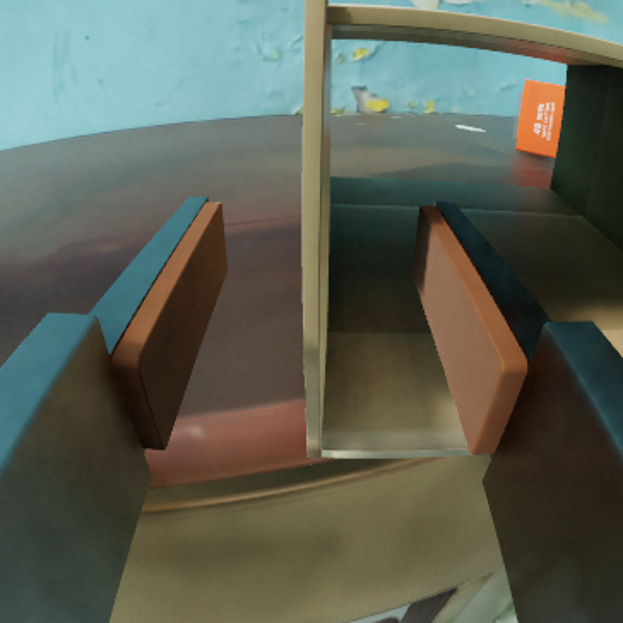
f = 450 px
* **remaining stroke from the gripper tips to the spot at <356, 360> (cm):** 1.1
* **wrist-cam vertical offset from the gripper axis to the spot at <404, 589> (cm; use signs: + is down):** 23.1
* **the spot at <384, 278> left-right offset relative to the gripper (cm; positive means right):** 2.2
* **TCP lateral offset to the spot at <404, 589> (cm; count right as positive):** 5.4
* **TCP to the spot at <384, 278> along tool axis (cm):** 5.5
* **the spot at <356, 360> lateral offset from jaws (cm; count right as positive):** 1.0
* **lens-to-spot at <404, 589> distance (cm):** 21.6
* **wrist cam up-down from the gripper's centerline to the spot at <384, 278> (cm; positive means down):** 4.0
